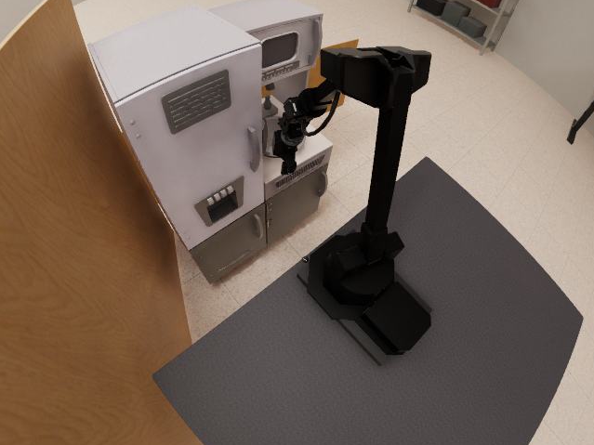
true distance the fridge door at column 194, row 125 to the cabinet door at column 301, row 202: 24 inches
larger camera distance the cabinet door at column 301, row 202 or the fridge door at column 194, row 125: the cabinet door
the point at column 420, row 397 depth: 17 inches
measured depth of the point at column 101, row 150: 21 inches
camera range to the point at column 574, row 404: 33 inches
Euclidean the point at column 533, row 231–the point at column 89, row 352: 75 inches
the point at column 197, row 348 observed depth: 17 inches
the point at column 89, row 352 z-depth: 13 inches
